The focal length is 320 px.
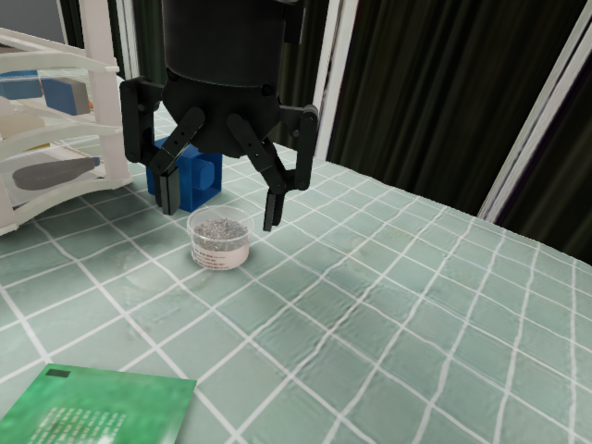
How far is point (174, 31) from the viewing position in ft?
0.599

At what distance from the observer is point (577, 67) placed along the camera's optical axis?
1.579 feet

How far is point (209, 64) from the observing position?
0.604ft

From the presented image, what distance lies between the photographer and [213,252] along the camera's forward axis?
10.64 inches

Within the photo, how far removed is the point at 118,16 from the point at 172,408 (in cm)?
97.4

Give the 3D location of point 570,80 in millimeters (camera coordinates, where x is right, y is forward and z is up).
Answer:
(417, 491, 216)

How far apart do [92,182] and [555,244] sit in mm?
707

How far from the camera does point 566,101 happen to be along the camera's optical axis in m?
0.506

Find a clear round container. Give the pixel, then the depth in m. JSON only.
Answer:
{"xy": [218, 257], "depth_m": 0.274}

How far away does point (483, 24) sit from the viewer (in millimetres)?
559

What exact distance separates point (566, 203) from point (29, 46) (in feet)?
2.537

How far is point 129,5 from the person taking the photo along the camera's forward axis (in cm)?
80.7

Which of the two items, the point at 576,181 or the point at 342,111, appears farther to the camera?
the point at 342,111

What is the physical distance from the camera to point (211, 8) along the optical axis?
0.558ft

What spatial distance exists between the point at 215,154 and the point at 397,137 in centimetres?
48.6

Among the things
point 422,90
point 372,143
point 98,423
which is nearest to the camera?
point 98,423

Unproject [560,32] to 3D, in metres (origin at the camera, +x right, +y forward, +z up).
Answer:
(0.406, 0.497, 0.291)

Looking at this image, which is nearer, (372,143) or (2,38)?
(2,38)
